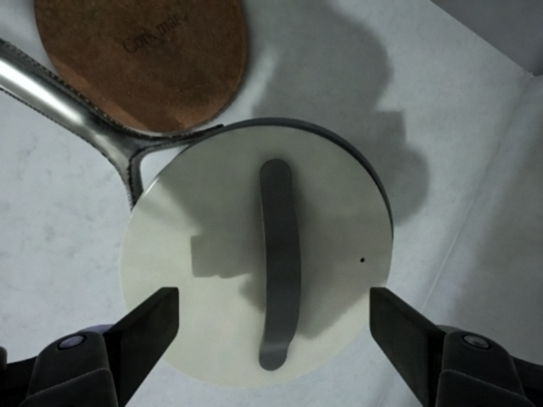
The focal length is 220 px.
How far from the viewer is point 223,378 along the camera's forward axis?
0.168 metres

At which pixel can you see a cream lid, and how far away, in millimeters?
(233,255), 153 millimeters

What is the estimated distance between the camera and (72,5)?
19.4 cm

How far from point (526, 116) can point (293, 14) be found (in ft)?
1.135

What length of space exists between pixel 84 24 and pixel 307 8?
0.218 m

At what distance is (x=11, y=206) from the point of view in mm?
218

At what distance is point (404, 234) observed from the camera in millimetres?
320

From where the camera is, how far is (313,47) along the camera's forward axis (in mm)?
250

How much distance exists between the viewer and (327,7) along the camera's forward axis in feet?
0.805

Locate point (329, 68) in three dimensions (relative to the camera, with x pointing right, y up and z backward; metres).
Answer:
(0.068, 0.158, -0.257)

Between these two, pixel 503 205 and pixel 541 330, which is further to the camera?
pixel 503 205

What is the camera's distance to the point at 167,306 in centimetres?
8.9

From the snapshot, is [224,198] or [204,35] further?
[204,35]

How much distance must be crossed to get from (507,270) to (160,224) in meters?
0.392

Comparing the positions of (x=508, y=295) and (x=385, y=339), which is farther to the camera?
(x=508, y=295)

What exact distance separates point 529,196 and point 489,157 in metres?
0.079

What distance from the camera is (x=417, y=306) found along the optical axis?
34.9 centimetres

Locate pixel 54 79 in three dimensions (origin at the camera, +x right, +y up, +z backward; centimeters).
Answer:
(-11.9, 6.8, -12.1)

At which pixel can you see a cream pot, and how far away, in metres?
(53,97), 0.122 metres
